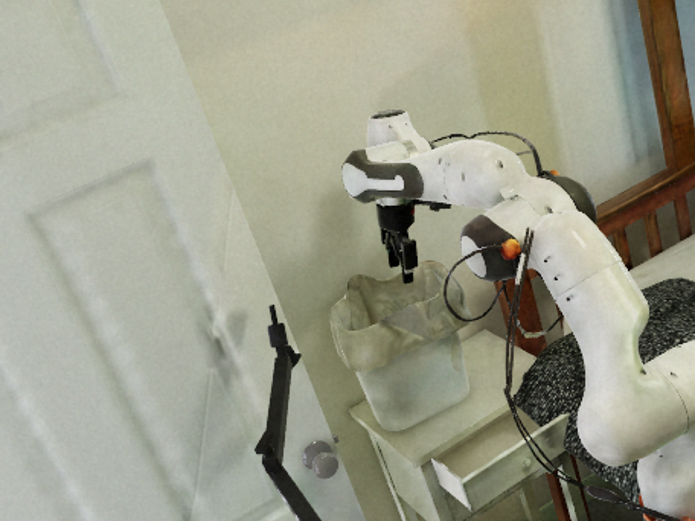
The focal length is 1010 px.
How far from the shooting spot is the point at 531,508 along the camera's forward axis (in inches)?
104.41

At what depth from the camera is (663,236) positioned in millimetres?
2683

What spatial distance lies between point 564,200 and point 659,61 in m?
0.993

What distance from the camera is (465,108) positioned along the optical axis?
7.531 feet

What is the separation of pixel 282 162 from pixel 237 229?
1.264ft

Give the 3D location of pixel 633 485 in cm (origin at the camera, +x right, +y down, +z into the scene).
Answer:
(58.1, 45.7, 202.1)

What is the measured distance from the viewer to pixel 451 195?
160.9 cm

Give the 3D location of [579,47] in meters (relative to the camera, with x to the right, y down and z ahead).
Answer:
(0.556, -0.508, 2.394)

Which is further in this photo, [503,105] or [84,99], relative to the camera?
[503,105]

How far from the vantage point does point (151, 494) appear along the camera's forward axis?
1869 millimetres

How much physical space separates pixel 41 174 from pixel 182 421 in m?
0.523

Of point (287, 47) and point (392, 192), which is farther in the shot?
point (287, 47)

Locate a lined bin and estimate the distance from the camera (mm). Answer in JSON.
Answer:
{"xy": [425, 354], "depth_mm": 2154}

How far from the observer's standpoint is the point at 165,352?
179.6cm

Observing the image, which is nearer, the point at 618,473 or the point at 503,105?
the point at 618,473

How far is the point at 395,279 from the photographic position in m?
2.233

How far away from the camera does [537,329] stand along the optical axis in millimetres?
2361

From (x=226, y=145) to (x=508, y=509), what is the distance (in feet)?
4.247
